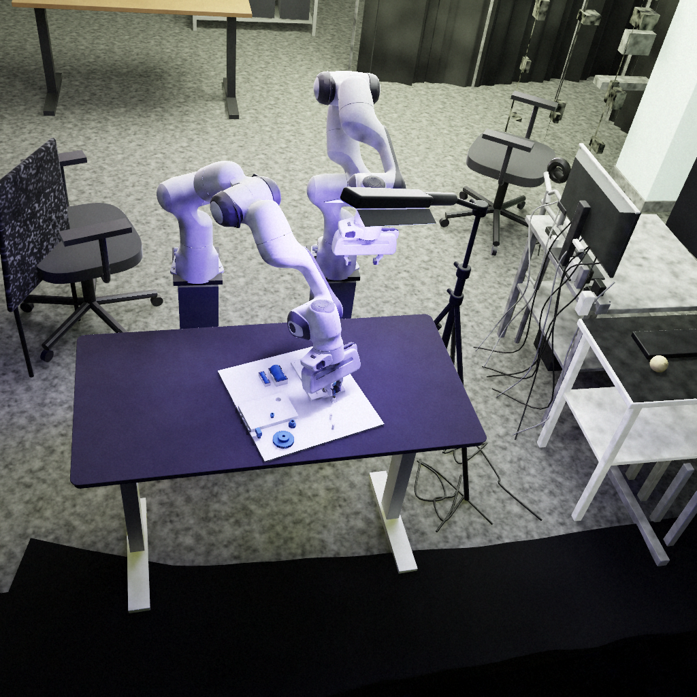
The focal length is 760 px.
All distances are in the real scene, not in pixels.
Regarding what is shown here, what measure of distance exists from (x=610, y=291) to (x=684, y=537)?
1.015m

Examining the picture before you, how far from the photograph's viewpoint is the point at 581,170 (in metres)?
2.951

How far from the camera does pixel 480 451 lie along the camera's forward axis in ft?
10.578

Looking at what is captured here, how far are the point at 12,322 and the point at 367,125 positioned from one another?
2.069m

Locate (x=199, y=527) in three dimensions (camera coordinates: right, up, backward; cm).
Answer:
(-55.0, -66.3, -280.1)

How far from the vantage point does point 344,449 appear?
7.169 feet

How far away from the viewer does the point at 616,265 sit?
2813 millimetres

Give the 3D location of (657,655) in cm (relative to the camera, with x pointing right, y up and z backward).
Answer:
(107.2, -106.4, -263.0)

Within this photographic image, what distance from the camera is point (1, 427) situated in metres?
3.042

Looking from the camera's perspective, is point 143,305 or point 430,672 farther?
point 143,305

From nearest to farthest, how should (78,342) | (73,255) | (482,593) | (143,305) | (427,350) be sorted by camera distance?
(78,342) < (427,350) < (482,593) < (73,255) < (143,305)

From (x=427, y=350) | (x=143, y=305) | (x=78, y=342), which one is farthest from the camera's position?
(x=143, y=305)

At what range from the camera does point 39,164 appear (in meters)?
2.898

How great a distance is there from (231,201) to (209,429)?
0.654 metres

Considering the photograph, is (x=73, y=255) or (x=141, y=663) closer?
(x=141, y=663)

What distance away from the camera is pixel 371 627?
8.472 ft

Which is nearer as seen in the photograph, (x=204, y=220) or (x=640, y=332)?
(x=204, y=220)

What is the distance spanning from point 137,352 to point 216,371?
0.854 feet

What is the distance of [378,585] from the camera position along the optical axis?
2698 mm

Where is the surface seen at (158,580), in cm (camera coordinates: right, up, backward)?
(-65.4, -80.2, -261.3)

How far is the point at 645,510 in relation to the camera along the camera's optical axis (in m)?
3.096

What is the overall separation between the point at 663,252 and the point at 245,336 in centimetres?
189.6

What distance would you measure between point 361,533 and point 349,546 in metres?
0.074
